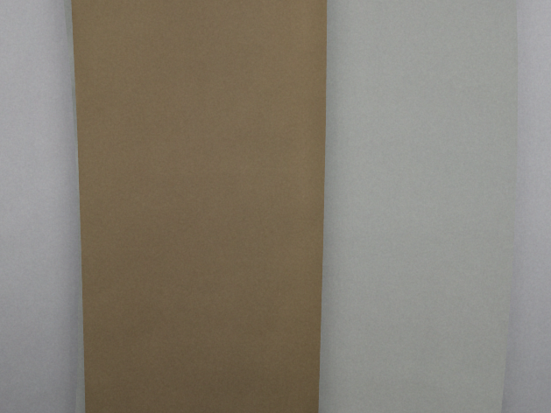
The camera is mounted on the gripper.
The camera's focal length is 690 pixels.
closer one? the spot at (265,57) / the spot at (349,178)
That's the spot at (265,57).
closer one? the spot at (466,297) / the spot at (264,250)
That's the spot at (264,250).
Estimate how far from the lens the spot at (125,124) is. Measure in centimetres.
7.4cm or so.
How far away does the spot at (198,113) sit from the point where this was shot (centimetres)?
7.4cm from the camera.
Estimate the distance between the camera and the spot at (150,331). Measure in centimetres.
Estimated at 7.7cm.
